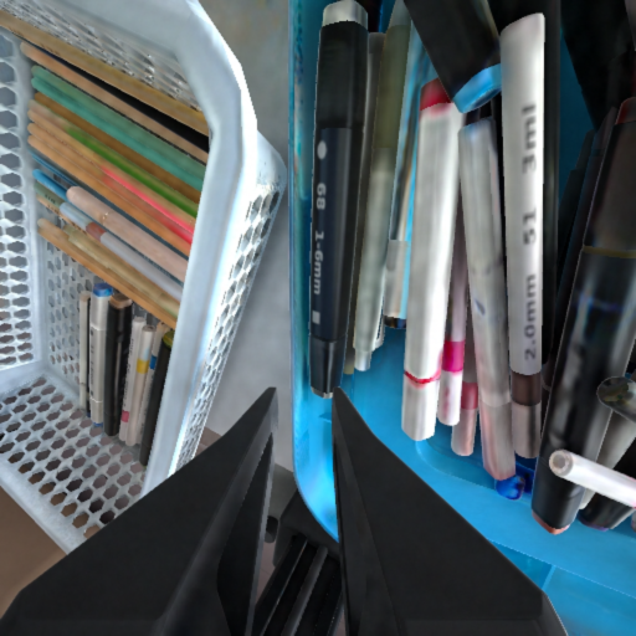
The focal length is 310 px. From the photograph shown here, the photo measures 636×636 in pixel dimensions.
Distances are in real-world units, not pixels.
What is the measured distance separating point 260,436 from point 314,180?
3.70 inches

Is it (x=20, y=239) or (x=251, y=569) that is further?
(x=20, y=239)

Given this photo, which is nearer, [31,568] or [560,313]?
[560,313]

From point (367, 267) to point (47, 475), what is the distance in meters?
0.321

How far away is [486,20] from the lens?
7.9 cm

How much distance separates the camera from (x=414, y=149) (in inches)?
4.23

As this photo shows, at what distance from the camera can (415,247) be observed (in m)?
0.112

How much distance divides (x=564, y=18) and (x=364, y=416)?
0.539ft

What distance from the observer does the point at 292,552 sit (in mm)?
438

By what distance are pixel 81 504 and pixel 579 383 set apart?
0.345m

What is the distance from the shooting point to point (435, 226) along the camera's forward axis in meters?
0.104

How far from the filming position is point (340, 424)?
3.16 inches

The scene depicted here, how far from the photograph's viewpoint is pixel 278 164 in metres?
0.138

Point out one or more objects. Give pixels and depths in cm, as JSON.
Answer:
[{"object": "thick black marker", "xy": [339, 194], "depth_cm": 11.8}, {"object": "white marker", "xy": [432, 232], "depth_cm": 10.5}]

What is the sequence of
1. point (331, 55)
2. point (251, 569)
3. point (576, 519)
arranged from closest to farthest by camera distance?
point (251, 569)
point (331, 55)
point (576, 519)

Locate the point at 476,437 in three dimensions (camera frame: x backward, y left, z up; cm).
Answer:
(-15.7, -7.9, -6.0)

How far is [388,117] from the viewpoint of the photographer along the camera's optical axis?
11.0 centimetres

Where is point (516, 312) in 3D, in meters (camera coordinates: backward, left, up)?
(-0.101, -0.064, 0.002)
